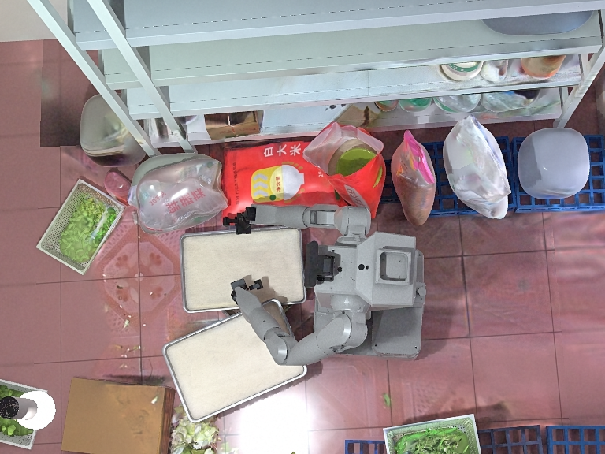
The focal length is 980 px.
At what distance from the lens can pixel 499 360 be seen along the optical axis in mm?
4709

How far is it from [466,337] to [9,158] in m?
2.521

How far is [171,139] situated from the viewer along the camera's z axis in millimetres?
4773

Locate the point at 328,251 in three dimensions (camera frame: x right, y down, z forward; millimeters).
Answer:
(98, 95, 3735)

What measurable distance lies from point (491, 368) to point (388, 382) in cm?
50.1

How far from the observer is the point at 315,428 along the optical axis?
15.417 feet

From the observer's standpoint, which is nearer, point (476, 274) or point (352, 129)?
point (352, 129)

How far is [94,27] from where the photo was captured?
3565 mm

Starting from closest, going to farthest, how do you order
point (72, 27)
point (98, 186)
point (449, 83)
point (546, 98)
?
point (72, 27) < point (449, 83) < point (546, 98) < point (98, 186)

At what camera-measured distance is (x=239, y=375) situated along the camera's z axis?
4.476 metres

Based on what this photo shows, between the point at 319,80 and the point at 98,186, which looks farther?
the point at 98,186

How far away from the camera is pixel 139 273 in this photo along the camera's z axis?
4919 mm

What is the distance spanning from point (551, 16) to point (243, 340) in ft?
6.441

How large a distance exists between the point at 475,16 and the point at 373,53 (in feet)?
1.708

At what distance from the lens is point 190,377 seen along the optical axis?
4.492 m

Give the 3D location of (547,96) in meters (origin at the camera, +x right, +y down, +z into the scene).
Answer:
(1.176, -0.627, 4.692)

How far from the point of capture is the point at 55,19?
10.886ft

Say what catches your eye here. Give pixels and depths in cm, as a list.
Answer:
- carton (110, 424): 451.9 cm
- blue crate (538, 441): 451.6 cm
